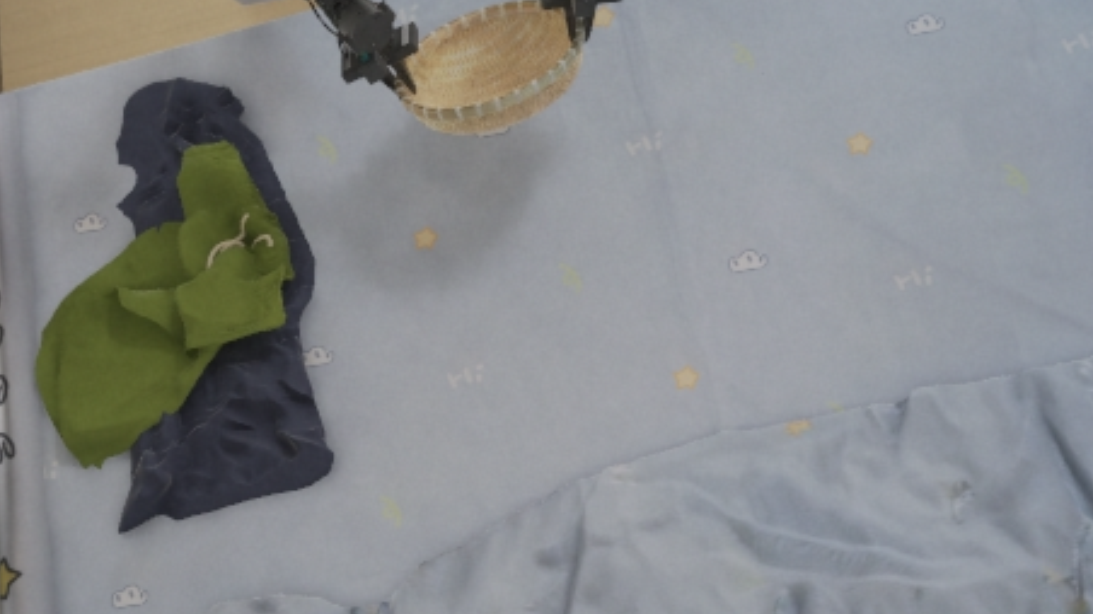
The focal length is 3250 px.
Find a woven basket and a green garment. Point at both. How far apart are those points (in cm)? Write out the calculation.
Woven basket: pixel (521, 97), depth ≈ 433.8 cm
Green garment: pixel (85, 371), depth ≈ 460.8 cm
Difference in the image plane ≈ 70.1 cm
Depth difference = 460.8 - 433.8 = 27.0 cm
Distance = √(difference in the image plane² + depth difference²) = √(70.1² + 27.0²) = 75.1 cm
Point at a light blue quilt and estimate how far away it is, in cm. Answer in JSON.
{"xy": [920, 547], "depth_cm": 412.1}
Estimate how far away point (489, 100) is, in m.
4.505
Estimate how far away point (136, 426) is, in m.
4.532
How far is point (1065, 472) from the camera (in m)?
4.121
